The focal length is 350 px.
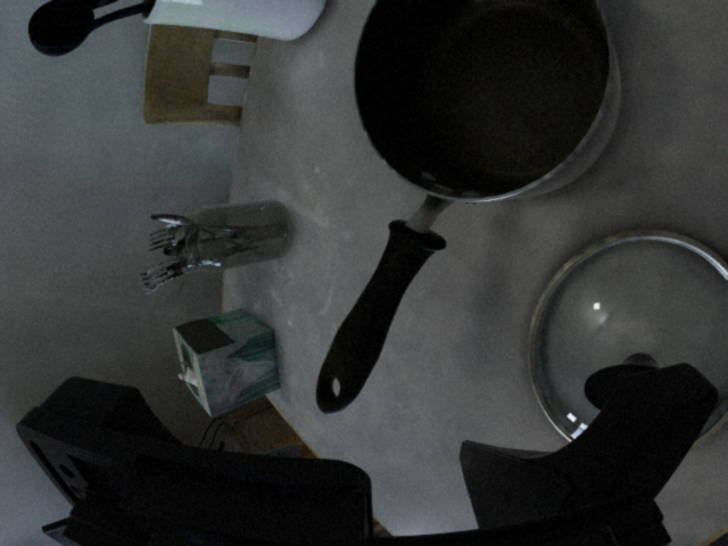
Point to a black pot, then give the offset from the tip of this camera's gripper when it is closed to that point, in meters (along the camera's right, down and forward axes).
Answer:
[522, 101], offset (0.103, -0.200, 0.065)

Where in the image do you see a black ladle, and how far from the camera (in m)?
(58, 27), 0.224 m

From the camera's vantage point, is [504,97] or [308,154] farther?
[308,154]

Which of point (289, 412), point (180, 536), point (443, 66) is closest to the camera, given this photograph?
point (180, 536)

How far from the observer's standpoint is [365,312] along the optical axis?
0.213m

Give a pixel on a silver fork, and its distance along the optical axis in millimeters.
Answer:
(174, 269), 370 millimeters

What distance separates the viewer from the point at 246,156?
0.485m

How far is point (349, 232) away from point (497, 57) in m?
0.220

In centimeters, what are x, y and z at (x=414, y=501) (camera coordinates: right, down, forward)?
(6.4, 28.6, 37.7)

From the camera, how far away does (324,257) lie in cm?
39.9

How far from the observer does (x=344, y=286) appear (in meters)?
0.385

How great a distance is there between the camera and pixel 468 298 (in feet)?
0.919

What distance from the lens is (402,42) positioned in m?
0.225

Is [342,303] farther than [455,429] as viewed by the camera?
Yes

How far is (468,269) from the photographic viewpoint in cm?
27.5

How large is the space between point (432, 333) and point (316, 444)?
1.059 ft

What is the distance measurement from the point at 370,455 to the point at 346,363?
272 mm

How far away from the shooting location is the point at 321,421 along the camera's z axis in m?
0.483

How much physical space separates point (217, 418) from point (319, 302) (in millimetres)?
912

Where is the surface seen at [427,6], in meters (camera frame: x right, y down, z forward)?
(0.046, -0.195, 0.204)

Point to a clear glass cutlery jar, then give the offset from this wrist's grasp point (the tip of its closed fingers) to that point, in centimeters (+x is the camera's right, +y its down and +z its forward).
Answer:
(223, 231), offset (-15.9, -12.6, 21.5)
